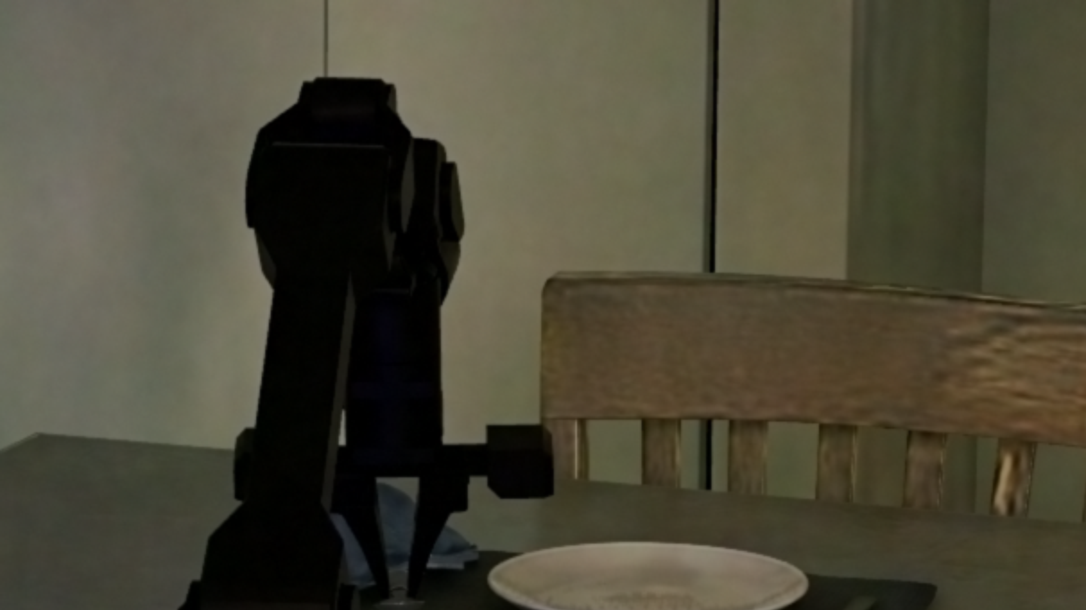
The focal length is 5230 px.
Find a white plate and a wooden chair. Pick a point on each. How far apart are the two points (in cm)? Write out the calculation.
White plate: pixel (601, 592), depth ≈ 324.3 cm
Wooden chair: pixel (844, 370), depth ≈ 360.5 cm
Gap in the image plane ≈ 21.9 cm
Depth gap = 360.5 − 324.3 = 36.2 cm
Straight-line distance = √(gap in the image plane² + depth gap²) = √(21.9² + 36.2²) = 42.3 cm
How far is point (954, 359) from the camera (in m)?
3.587
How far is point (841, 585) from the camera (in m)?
3.292
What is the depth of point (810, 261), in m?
4.804
